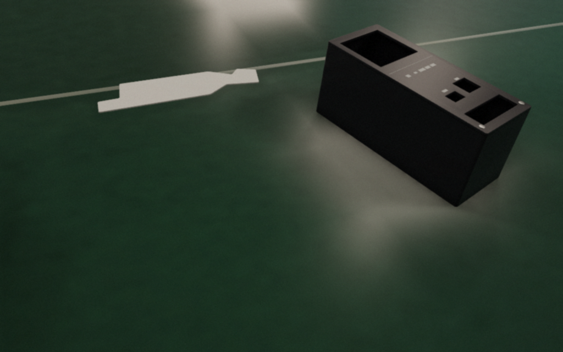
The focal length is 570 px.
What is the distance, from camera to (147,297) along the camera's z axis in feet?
0.698

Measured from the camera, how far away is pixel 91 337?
19.8cm

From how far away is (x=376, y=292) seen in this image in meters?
0.226

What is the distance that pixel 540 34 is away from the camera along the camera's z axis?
434 millimetres

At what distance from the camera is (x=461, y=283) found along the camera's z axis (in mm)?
235

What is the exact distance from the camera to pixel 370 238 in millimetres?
249

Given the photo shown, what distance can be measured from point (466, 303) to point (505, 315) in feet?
0.051

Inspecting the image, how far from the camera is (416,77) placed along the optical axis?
0.273m

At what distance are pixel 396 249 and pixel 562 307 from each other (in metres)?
0.070

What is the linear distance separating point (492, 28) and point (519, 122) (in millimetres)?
195

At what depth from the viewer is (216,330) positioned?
8.08 inches

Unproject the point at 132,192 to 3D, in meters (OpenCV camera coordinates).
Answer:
(-0.067, 0.007, 0.255)

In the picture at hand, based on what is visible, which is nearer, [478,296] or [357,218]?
[478,296]

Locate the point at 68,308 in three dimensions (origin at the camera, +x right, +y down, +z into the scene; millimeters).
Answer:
(-77, 48, 205)

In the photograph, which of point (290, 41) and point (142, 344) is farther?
point (290, 41)

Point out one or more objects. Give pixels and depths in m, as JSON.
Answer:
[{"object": "dark grey enclosure", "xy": [391, 86], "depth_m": 0.271}]

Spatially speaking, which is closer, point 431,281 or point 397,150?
point 431,281

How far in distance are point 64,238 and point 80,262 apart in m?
0.015
